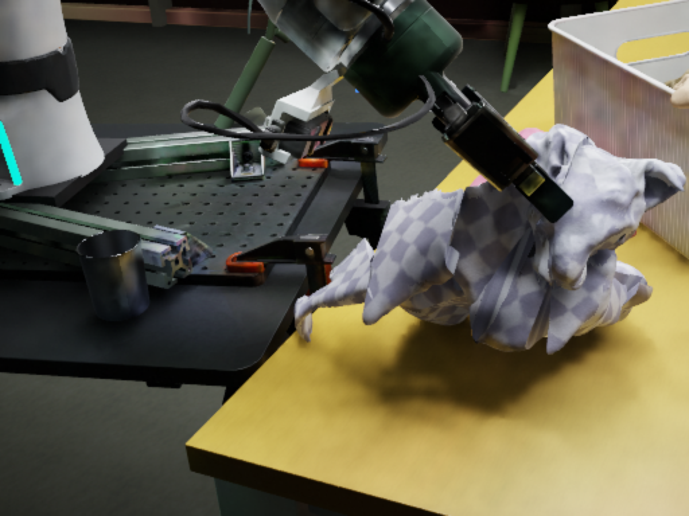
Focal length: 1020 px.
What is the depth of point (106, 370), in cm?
89.9
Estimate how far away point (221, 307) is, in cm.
96.6
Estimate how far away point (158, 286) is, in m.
1.014
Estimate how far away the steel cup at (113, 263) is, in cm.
99.8
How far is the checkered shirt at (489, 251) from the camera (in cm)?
77.7
